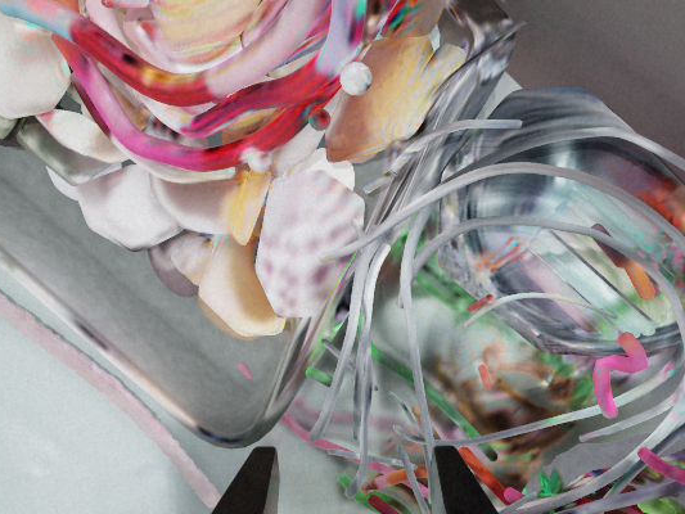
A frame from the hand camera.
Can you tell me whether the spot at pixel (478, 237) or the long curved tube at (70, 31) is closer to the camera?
the long curved tube at (70, 31)
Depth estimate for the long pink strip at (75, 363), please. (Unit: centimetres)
roughly 25.2 cm
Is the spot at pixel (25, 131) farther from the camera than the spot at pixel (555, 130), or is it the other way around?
the spot at pixel (25, 131)
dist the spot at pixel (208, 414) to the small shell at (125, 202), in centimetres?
roughly 8.8 cm
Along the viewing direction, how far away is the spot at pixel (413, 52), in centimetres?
roughly 21.8 cm
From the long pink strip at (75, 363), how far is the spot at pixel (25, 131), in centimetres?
roughly 9.7 cm
